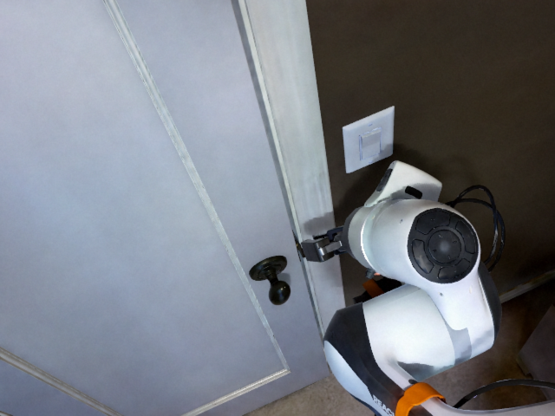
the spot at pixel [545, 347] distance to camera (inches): 65.4
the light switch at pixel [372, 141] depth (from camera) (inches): 36.9
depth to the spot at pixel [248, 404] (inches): 72.9
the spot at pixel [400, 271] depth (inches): 25.9
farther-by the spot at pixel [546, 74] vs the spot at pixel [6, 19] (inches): 16.2
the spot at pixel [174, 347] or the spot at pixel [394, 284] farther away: spot at pixel [174, 347]
